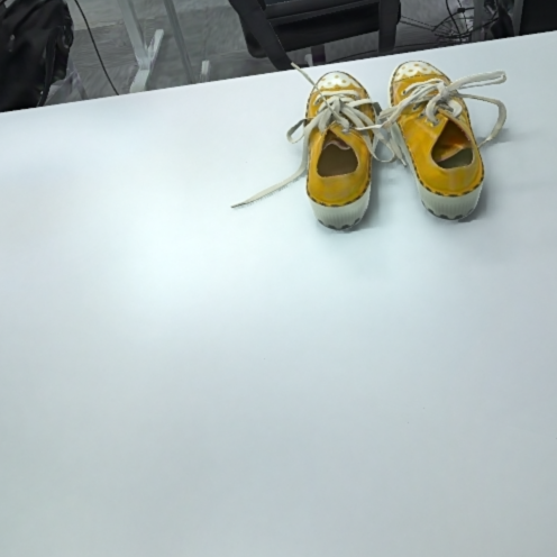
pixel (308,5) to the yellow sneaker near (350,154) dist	107 cm
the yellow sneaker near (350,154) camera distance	66 cm
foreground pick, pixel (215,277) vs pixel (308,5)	Pixel (215,277)
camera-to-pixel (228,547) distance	42 cm
